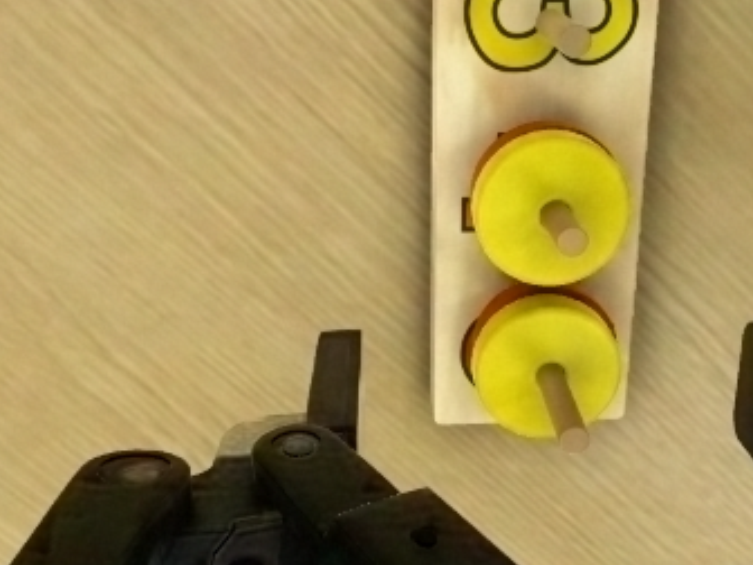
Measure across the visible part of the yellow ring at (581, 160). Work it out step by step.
True span ≈ 3.6 cm
Edges: (495, 263), (605, 152)
Span in pixels = √((605 - 495)² + (263 - 152)²) = 156 px
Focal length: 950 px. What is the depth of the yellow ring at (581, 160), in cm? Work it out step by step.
Distance from the camera = focal length × true span / span in pixels = 950 × 3.6 / 156 = 21.9 cm
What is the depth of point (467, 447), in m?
0.28
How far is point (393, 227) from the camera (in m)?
0.26
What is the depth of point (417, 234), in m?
0.26
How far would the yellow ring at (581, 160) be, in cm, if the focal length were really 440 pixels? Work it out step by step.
Distance from the camera = focal length × true span / span in pixels = 440 × 3.6 / 156 = 10.2 cm
